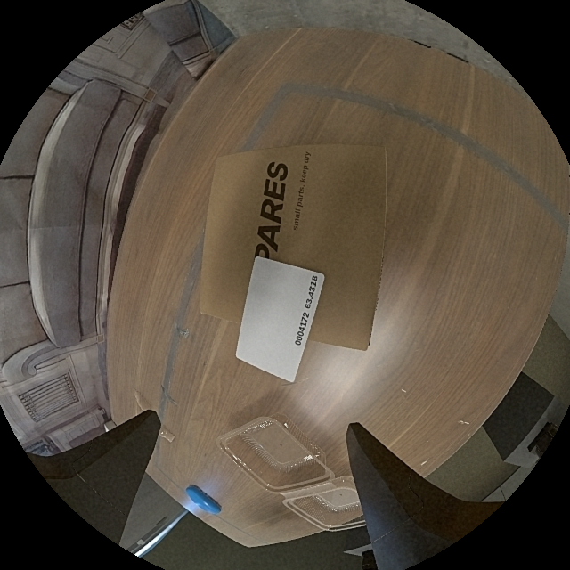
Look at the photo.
### So how far away from us is the clear clamshell container at (263,436) in this picture?
267 millimeters.

### Is the blue case at (192,492) nearer the camera than the white card at (285,329) is?
No.

### I'm wondering how far the brown cardboard packing box at (297,205) is from the white card at (285,329).
90 millimeters.

### Tell me how far into the scene point (182,94) sits, measured from the camera.
301 millimeters.

